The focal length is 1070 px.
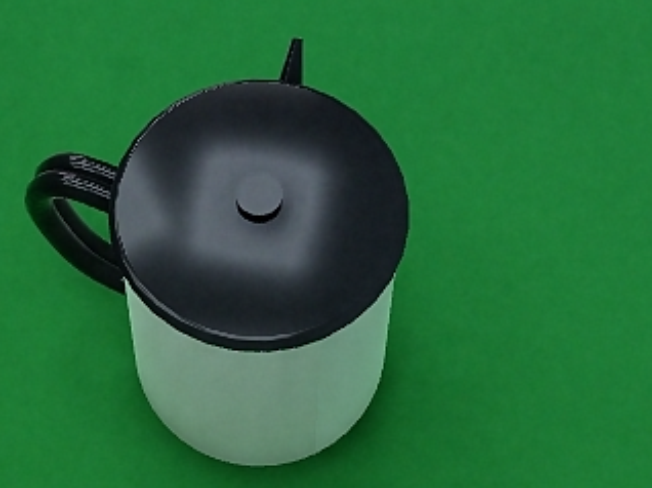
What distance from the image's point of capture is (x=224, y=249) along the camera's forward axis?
0.891ft

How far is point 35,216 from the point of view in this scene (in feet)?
1.056

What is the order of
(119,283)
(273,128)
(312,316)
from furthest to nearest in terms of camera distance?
1. (119,283)
2. (273,128)
3. (312,316)

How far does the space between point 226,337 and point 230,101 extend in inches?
2.62

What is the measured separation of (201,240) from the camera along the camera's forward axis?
0.272 meters

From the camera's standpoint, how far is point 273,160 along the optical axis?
0.926 ft

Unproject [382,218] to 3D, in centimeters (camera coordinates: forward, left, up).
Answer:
(27.7, -1.5, 0.7)

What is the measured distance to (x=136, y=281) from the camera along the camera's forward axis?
26.8 cm

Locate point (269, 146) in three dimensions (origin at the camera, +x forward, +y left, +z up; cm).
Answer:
(28.4, 1.5, 2.6)

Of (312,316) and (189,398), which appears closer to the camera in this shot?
(312,316)

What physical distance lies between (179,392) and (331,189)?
0.083 m

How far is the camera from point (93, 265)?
0.356 metres

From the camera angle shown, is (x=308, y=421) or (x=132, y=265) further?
(x=308, y=421)

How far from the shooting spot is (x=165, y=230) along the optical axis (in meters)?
0.273

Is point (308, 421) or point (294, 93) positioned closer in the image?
point (294, 93)

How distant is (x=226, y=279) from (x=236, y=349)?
1.8 cm

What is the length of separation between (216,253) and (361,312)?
0.130ft

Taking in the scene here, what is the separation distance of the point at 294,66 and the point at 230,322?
2.99 inches

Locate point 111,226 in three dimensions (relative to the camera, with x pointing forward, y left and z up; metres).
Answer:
(0.275, 0.055, 0.004)

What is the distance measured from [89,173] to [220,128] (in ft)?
0.141

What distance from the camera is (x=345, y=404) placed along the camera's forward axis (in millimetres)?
339

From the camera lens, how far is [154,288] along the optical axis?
0.874 feet

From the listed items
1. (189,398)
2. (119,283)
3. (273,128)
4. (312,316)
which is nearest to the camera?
(312,316)
